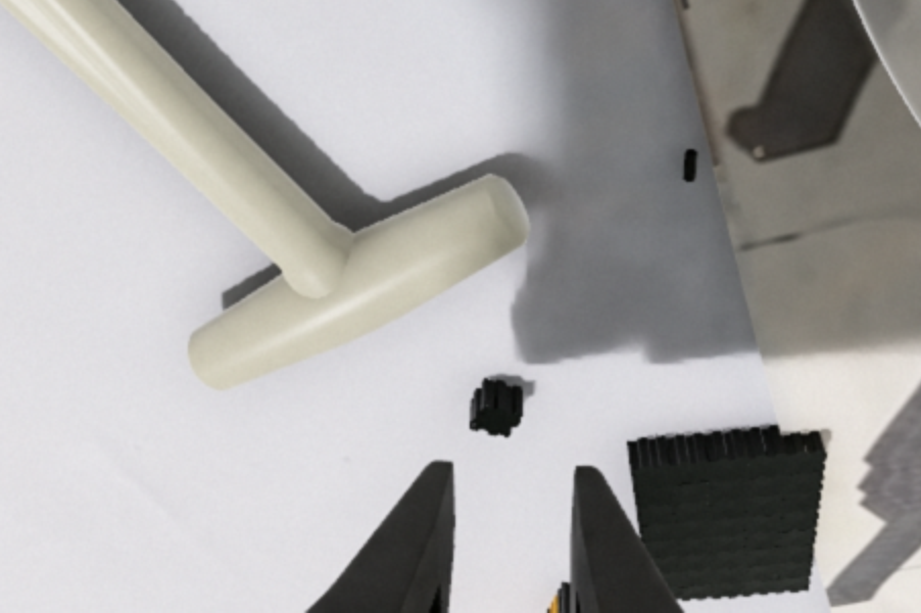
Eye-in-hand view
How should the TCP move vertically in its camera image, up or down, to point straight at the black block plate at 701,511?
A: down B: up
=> A
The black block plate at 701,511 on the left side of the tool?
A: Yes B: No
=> B
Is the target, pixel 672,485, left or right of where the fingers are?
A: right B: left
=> A
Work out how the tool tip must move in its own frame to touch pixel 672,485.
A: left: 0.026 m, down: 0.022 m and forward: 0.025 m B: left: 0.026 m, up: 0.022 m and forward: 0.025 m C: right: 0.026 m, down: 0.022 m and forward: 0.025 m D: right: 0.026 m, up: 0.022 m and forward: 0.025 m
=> C
